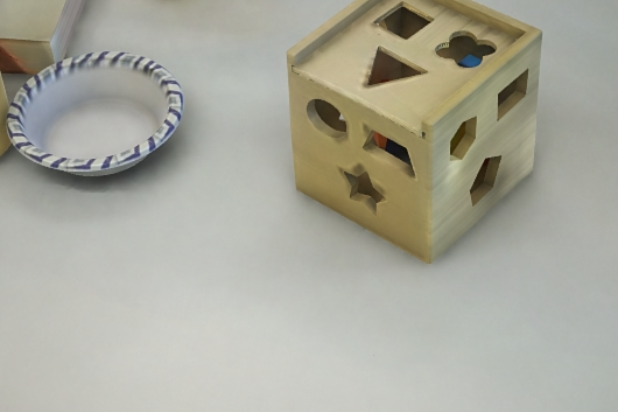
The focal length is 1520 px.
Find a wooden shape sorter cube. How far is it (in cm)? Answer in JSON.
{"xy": [419, 214], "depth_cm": 114.1}
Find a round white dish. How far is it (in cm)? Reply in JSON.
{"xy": [88, 123], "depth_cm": 132.4}
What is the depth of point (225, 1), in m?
1.432
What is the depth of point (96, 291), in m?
1.181
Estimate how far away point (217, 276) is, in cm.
118.2
